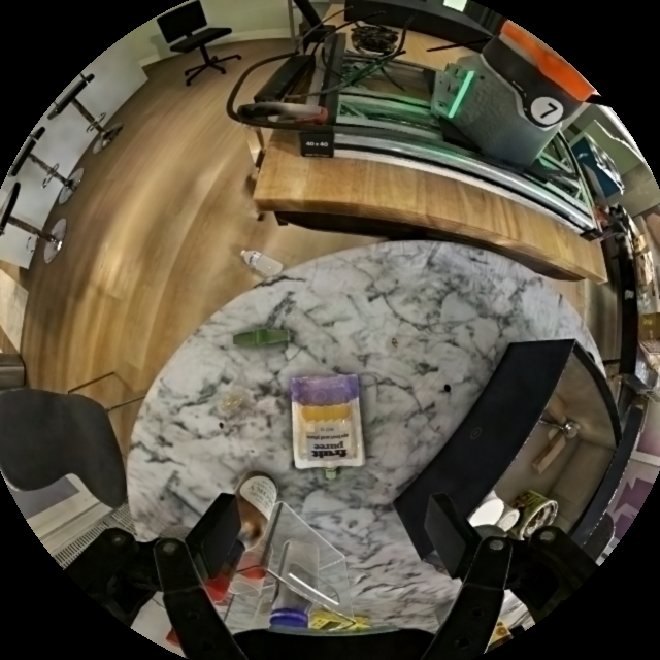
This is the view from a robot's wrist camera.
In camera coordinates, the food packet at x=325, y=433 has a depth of 247 mm.
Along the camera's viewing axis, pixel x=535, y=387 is 187 mm out.
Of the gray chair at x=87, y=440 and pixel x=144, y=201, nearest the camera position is the gray chair at x=87, y=440.
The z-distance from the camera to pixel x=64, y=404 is 544 mm.
